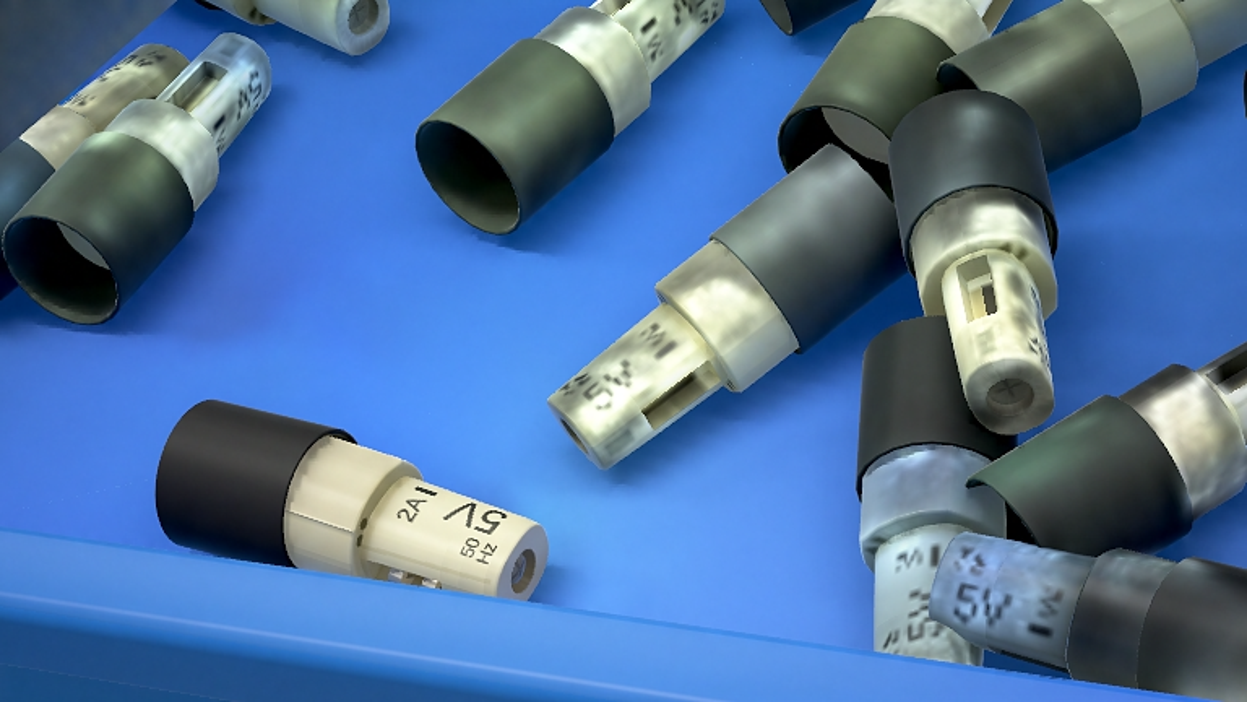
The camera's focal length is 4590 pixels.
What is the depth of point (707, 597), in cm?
64.6
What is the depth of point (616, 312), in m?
0.694
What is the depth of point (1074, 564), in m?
0.603
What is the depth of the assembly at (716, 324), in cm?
65.9
